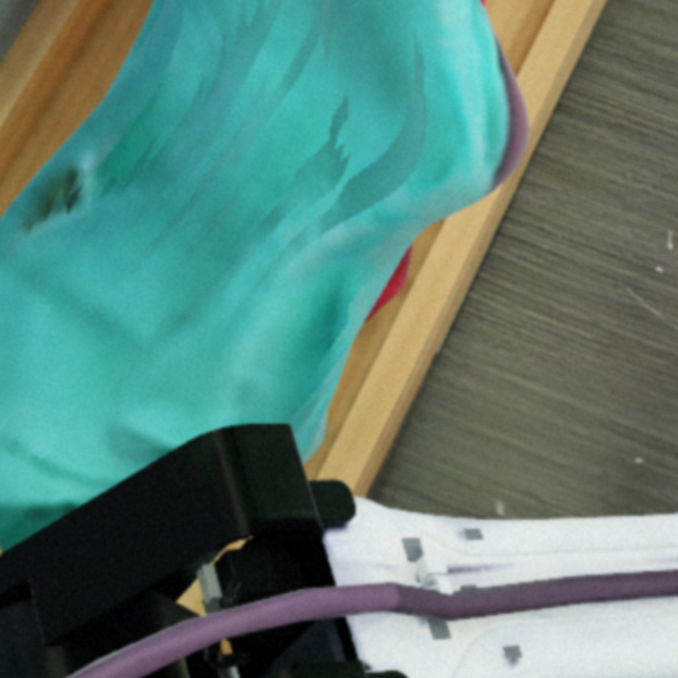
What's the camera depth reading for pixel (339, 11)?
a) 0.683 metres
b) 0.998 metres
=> a
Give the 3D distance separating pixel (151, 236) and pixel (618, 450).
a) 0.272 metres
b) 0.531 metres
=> a
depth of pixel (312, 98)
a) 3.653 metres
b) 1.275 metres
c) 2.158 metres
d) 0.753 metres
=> d
